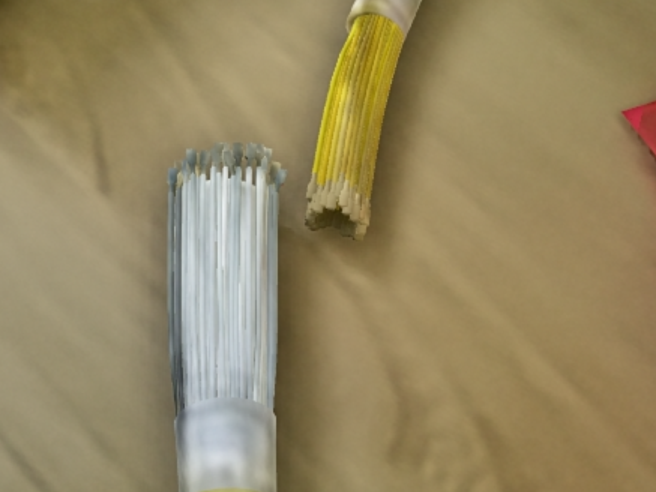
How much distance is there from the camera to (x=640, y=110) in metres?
0.328

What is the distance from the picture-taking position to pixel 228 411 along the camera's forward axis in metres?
0.239

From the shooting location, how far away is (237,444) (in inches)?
9.25

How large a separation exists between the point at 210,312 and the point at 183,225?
0.93 inches

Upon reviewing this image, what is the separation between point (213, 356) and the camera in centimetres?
24.7

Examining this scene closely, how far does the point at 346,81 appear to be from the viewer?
0.301 m

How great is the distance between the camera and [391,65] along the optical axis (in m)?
0.308

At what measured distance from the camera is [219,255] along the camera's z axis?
0.854 feet

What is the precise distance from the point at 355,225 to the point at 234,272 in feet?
0.136

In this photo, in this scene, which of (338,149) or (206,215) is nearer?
(206,215)

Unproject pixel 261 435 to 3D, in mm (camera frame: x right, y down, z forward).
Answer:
(-12, 35, 239)

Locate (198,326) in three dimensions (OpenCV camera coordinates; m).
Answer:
(-0.025, 0.016, 0.254)

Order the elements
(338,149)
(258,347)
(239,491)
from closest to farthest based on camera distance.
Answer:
1. (239,491)
2. (258,347)
3. (338,149)

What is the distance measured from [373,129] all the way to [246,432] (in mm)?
89

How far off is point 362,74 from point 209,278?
0.071m

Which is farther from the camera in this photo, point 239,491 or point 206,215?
point 206,215

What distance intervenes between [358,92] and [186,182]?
4.9cm

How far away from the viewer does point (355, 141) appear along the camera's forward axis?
0.291m

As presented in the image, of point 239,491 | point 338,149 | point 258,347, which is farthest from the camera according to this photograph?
point 338,149

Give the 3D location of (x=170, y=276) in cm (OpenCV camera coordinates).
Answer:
(-3.2, 0.6, 26.6)

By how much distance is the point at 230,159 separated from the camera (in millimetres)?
274

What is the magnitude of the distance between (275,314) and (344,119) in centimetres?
5.5
